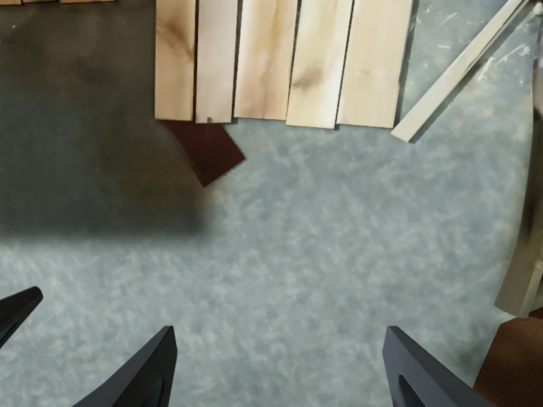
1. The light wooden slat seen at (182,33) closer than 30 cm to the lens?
No.
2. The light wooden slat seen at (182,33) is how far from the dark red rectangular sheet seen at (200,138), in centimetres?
13.8 cm or so.
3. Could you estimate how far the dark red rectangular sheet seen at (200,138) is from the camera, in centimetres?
That's 45.5 cm.
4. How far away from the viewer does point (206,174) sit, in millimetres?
Maybe 458 mm.
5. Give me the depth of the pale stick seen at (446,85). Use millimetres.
The depth is 399 mm.
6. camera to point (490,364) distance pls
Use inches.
I'd estimate 16.9 in.
